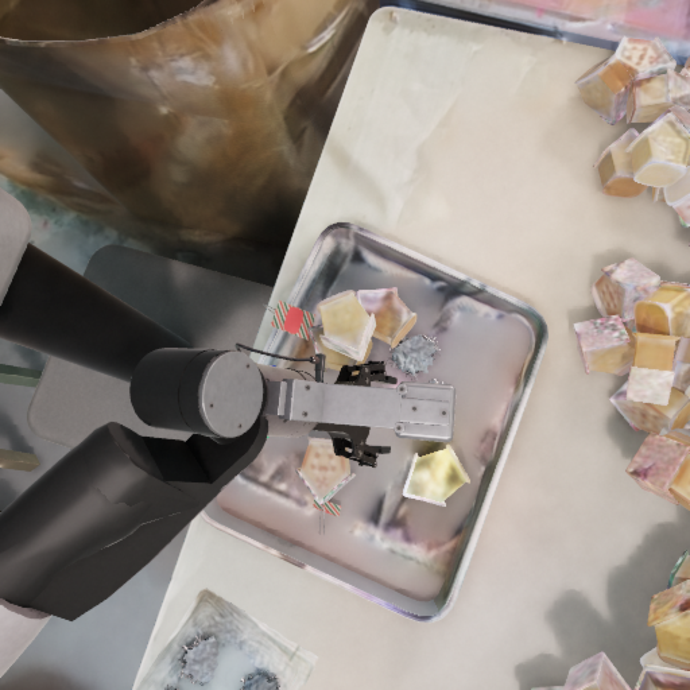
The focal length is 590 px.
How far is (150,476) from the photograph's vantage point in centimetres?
38.0

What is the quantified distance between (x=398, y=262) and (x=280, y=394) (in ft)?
1.400

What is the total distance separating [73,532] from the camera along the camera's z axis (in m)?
0.367

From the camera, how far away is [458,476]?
70.8cm

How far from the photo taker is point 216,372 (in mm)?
382

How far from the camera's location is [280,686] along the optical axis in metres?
0.715

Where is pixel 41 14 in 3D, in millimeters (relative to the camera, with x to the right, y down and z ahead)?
(-623, -679, 1208)

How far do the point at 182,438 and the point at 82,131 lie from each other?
0.676m

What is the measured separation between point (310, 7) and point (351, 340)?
50.4cm

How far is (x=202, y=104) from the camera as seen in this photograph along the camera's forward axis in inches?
38.04

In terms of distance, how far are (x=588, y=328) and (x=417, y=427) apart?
0.382 m

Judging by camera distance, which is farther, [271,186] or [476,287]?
[271,186]

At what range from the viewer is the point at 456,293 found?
0.801 metres

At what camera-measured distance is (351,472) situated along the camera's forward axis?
2.504ft

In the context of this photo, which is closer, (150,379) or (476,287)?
(150,379)

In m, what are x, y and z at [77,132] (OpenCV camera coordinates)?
(-0.562, -0.446, 1.237)
